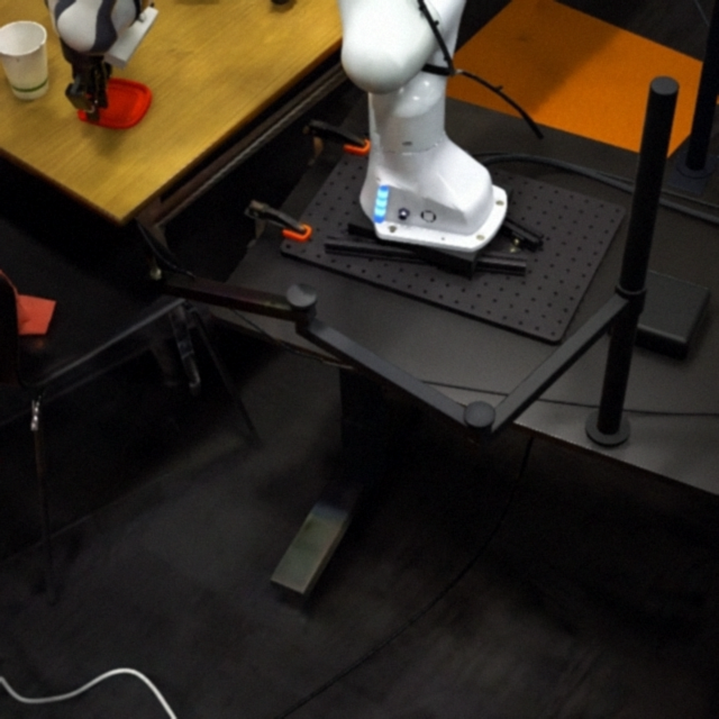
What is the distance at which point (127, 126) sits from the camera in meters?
2.709

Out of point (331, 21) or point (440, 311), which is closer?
point (440, 311)

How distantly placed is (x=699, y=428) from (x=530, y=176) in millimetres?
552

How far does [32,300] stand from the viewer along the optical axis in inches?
110.82

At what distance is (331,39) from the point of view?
285.2 centimetres

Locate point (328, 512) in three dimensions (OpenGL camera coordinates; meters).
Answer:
(-0.057, -0.281, -2.987)

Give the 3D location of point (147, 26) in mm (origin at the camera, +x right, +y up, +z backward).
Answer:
(-334, 525, -2568)

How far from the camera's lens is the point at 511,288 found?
2.422 metres

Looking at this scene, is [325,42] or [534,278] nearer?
[534,278]

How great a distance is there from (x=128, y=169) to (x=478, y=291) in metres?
0.634

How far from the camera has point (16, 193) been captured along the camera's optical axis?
2.961m

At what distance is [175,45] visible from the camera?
284.9 centimetres

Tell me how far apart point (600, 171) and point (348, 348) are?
81.8 centimetres

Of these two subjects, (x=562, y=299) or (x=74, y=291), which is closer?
(x=562, y=299)

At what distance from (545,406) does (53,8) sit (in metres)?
0.975

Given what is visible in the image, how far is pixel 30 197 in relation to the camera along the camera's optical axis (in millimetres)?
2961

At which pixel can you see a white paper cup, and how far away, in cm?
(28, 82), 273.0 cm

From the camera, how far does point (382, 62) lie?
2.143 metres
